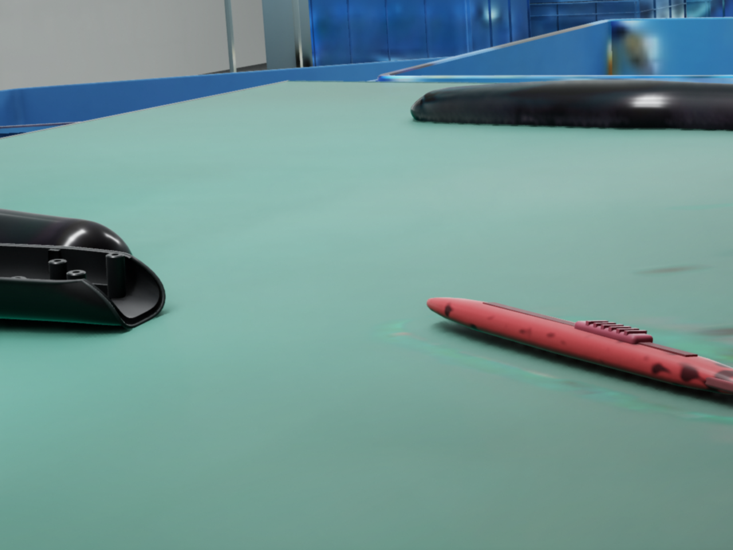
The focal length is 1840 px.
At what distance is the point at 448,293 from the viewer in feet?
1.640

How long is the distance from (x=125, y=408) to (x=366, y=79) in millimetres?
1085

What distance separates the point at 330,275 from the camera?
0.530 metres

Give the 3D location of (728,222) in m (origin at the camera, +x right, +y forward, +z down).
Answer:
(0.115, 0.581, -0.017)

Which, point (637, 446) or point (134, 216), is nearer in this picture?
point (637, 446)

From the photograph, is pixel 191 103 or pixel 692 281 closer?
pixel 692 281

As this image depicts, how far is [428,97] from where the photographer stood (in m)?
0.873

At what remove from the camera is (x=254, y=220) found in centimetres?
62.9

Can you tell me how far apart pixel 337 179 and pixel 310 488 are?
378 millimetres

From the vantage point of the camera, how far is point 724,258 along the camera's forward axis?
0.526 metres

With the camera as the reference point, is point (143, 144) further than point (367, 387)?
Yes

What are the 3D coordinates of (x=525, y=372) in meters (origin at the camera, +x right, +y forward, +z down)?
(0.036, 0.414, 0.022)

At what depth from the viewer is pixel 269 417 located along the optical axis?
0.388m

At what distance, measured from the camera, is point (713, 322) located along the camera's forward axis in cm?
45.2

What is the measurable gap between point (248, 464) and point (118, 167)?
435 millimetres

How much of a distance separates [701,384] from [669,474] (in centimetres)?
4.9

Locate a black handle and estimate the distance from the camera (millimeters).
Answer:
(588,110), 821 millimeters

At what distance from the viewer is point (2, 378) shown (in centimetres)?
43.2
